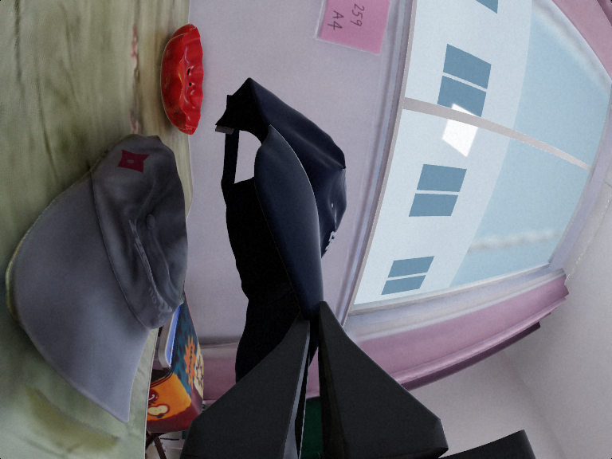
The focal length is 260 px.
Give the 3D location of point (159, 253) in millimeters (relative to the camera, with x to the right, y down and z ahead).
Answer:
(-161, 27, 259)

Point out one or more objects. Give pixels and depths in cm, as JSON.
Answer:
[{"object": "grey cap", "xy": [63, 281], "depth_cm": 9.6}, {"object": "pink curtain", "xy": [446, 342], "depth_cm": 104.2}, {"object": "red fluted dish", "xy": [177, 60], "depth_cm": 27.3}, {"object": "navy blue cap", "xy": [274, 237], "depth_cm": 8.8}]

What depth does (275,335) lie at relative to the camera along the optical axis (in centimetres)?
16.4

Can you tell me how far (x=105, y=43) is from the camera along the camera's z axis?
138 mm

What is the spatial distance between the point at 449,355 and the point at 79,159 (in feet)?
4.488

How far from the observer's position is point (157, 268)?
0.242 meters

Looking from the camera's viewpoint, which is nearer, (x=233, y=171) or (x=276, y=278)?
(x=276, y=278)

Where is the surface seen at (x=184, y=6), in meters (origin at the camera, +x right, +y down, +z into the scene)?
(-0.222, -0.407, 0.322)

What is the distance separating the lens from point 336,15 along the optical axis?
0.422 m

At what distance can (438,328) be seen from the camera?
1042 mm

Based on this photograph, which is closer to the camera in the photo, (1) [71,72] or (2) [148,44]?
(1) [71,72]

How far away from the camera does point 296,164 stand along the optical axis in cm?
14.6

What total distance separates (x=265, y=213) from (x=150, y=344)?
0.278 metres

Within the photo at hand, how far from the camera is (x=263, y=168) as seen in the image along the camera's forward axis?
0.348 ft

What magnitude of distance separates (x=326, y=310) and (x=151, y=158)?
0.672 ft

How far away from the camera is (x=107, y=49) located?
144mm

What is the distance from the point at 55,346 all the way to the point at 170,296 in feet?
0.568

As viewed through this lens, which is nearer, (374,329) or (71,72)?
(71,72)
